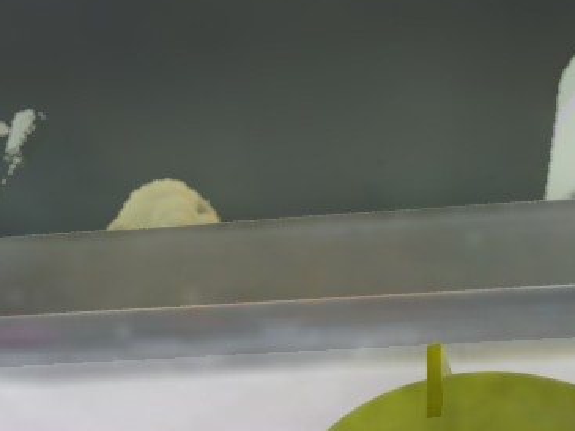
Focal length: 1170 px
Input: please estimate depth for point [331, 307]
Report lengths in centimeters. Reply in plain English.
Output: Roughly 17.2 cm from the viewpoint.
Input: Which one is deeper in the image, point [334, 353] or point [238, 246]? Reply in plain English.
Output: The more distant is point [238, 246].
Input: What's the camera depth reading for point [536, 309], in centimeters? Reply in plain English.
Output: Around 16.4 cm.
Input: How far from the camera would you say point [309, 389] is, in centimeters? Reply in plain English.
Output: I'd say 17.1 cm.
Input: Tell me the distance from the camera to point [416, 301]. Report lengths in centimeters. Reply in plain English.
Output: Close to 17.0 cm.
Input: Distance of point [207, 381] from the lens, in centimeters? Reply in plain English.
Output: Somewhere near 17.2 cm.
